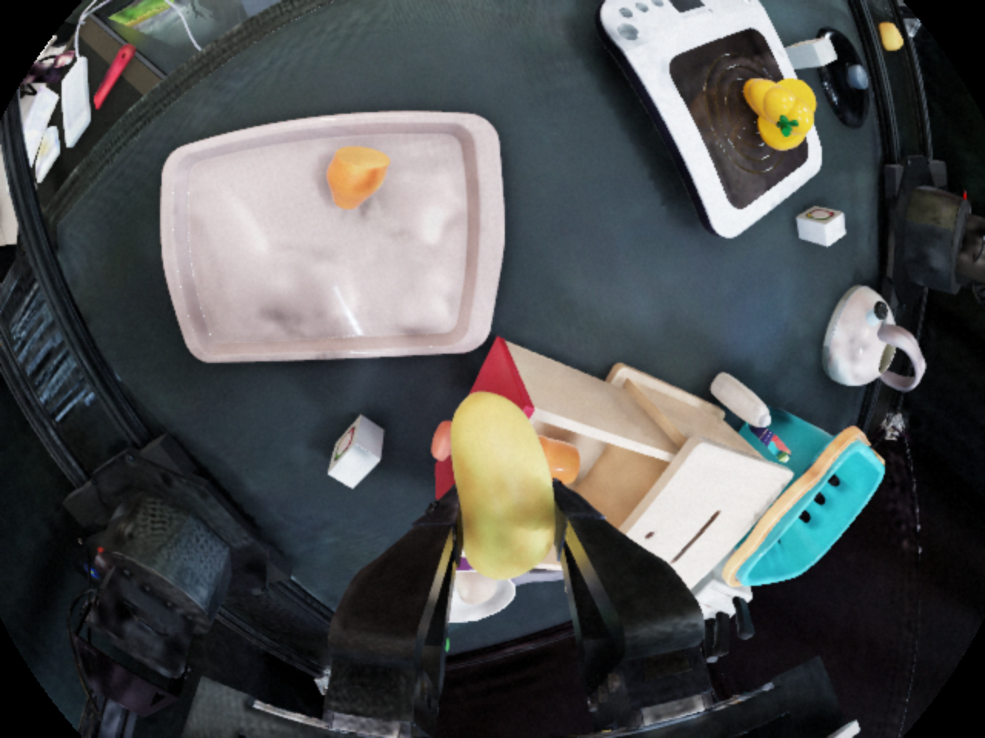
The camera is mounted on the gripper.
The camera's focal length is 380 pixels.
The yellow banana at <499, 448> less wide than 1.5 centimetres?
No
Find which of the pale pink tray and the yellow banana at <499, 448> lies farther from the camera.
The pale pink tray
So how far away from us is the squash at <776, 111> in this picture? No need to be exact. Spell it out.
Fourteen centimetres
How far is it from the pale pink tray at <428, 280> over to the squash at <776, 111>? No need to be exact. Spell it out.
Twenty-four centimetres
